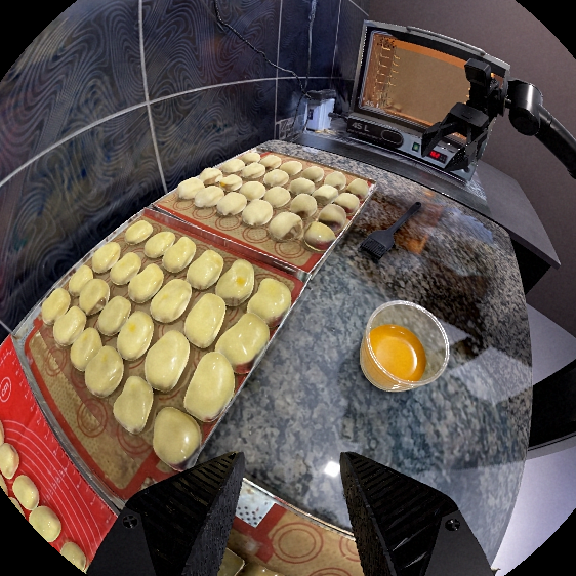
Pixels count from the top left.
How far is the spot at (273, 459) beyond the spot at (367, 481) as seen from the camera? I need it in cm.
12.9
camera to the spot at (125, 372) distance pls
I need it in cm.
22.9
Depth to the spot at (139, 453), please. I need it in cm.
17.7
